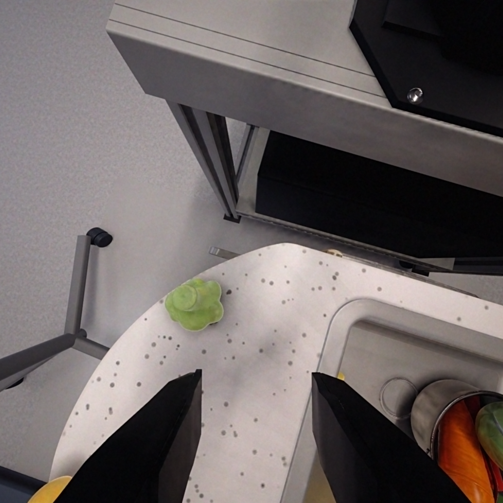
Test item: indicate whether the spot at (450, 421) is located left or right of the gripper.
right

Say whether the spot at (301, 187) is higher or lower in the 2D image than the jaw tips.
higher

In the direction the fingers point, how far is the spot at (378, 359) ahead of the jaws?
125 mm

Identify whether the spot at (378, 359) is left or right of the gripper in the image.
right

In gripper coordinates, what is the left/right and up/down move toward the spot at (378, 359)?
right 137 mm, down 50 mm

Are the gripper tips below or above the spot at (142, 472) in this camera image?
above

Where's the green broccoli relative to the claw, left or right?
left

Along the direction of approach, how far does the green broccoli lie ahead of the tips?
19 mm

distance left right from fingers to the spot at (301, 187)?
right 75 mm

